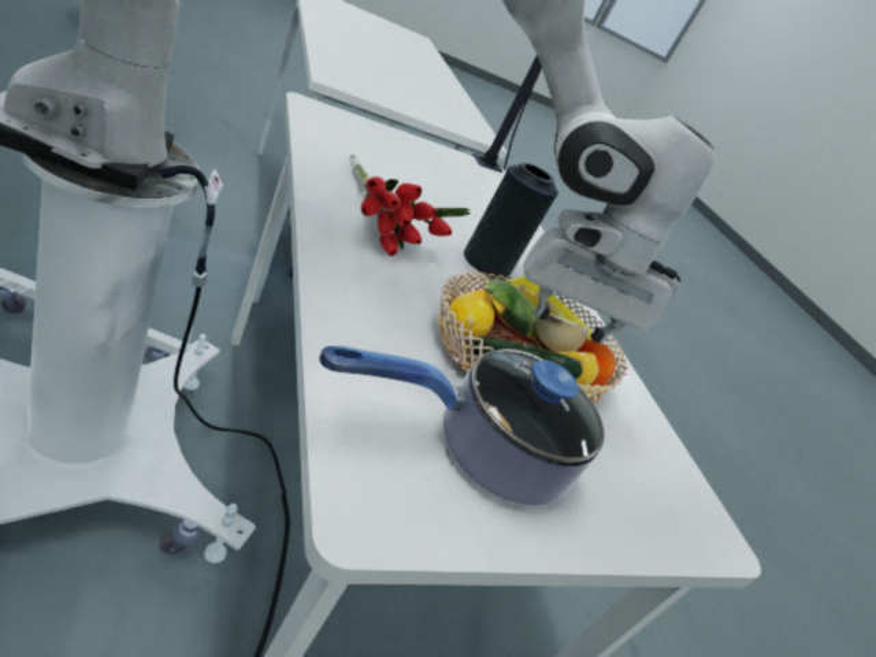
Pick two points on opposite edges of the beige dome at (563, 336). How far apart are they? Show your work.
Physical size ≈ 7.1 cm
Edge pixels: (536, 325), (582, 344)
Size in pixels = sqrt((582 - 536)^2 + (344 - 325)^2) = 50 px
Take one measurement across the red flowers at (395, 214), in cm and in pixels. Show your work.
Physical size ≈ 11.1 cm
Edge pixels: (381, 244), (410, 183)
Size in pixels = sqrt((410 - 381)^2 + (244 - 183)^2) = 68 px
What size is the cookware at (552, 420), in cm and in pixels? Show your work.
Physical size ≈ 17.1 cm
Edge pixels: (485, 353), (590, 458)
Size in pixels = sqrt((590 - 485)^2 + (458 - 353)^2) = 148 px
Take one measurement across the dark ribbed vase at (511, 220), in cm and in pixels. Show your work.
Physical size ≈ 9.6 cm
Edge pixels: (487, 207), (534, 233)
Size in pixels = sqrt((534 - 487)^2 + (233 - 207)^2) = 54 px
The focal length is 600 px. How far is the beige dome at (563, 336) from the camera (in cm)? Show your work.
Distance from the camera = focal length * physical size / size in pixels = 600 * 7.1 / 50 = 85.2 cm
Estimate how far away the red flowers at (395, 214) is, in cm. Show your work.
Distance from the camera = focal length * physical size / size in pixels = 600 * 11.1 / 68 = 97.9 cm
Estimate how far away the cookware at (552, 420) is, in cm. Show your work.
Distance from the camera = focal length * physical size / size in pixels = 600 * 17.1 / 148 = 69.3 cm
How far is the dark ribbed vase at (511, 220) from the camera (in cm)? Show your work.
Distance from the camera = focal length * physical size / size in pixels = 600 * 9.6 / 54 = 106.7 cm
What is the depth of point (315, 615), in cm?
63.6
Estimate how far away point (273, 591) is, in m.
1.259
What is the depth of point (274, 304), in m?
1.995
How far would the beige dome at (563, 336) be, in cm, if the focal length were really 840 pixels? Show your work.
Distance from the camera = focal length * physical size / size in pixels = 840 * 7.1 / 50 = 119.3 cm
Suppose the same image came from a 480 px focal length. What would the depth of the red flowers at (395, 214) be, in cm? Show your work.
Distance from the camera = focal length * physical size / size in pixels = 480 * 11.1 / 68 = 78.4 cm
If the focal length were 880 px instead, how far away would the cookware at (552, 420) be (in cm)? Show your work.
Distance from the camera = focal length * physical size / size in pixels = 880 * 17.1 / 148 = 101.7 cm
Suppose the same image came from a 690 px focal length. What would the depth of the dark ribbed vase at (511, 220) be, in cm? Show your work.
Distance from the camera = focal length * physical size / size in pixels = 690 * 9.6 / 54 = 122.7 cm
